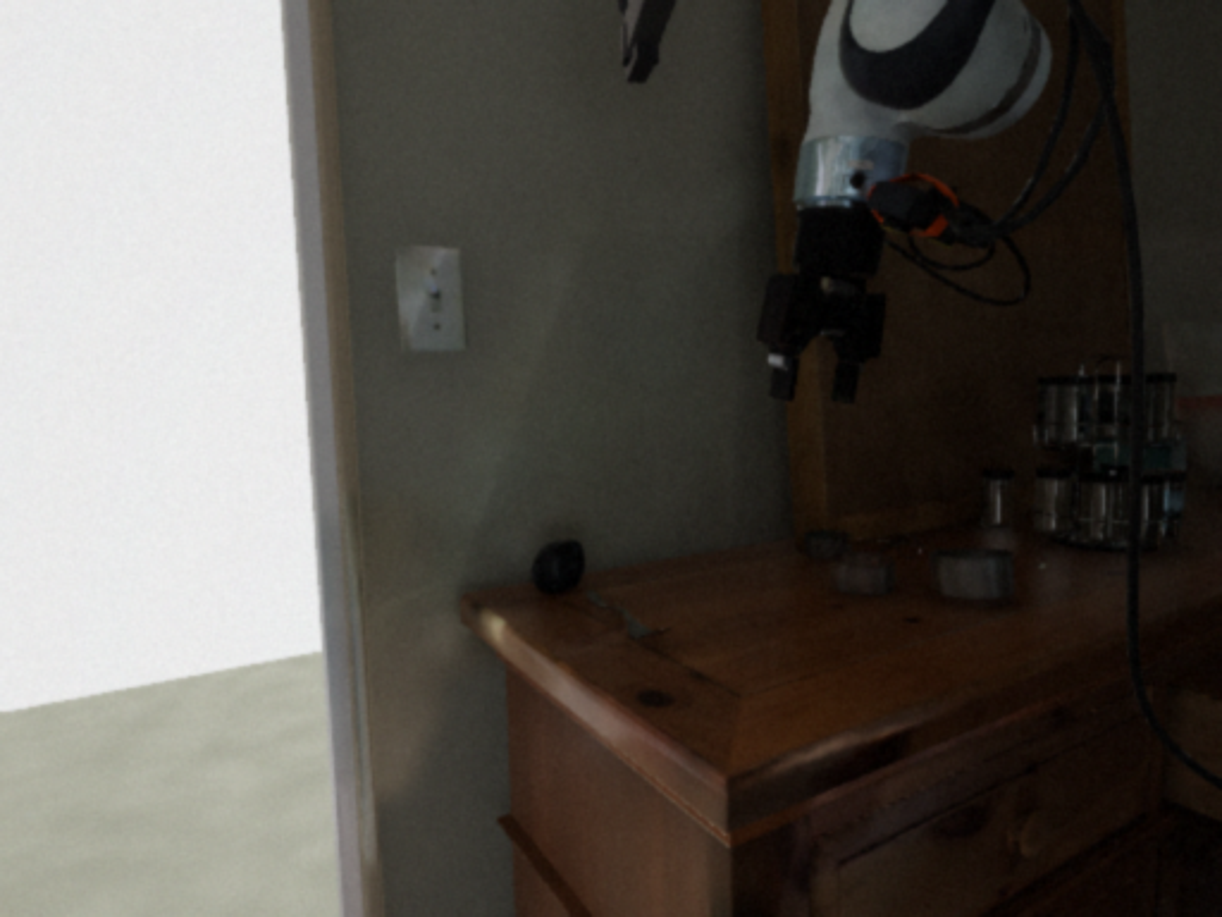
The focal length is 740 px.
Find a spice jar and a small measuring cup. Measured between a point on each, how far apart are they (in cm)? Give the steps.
Spice jar: pixel (996, 505), depth ≈ 113.9 cm
Small measuring cup: pixel (843, 540), depth ≈ 96.6 cm
Difference in the image plane ≈ 29.4 cm
Depth difference = 113.9 - 96.6 = 17.3 cm
Straight-line distance = √(difference in the image plane² + depth difference²) = √(29.4² + 17.3²) = 34.1 cm
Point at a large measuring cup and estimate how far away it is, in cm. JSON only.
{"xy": [965, 567], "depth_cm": 76.2}
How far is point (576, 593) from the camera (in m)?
0.844
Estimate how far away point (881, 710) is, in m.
0.533
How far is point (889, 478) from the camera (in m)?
1.102
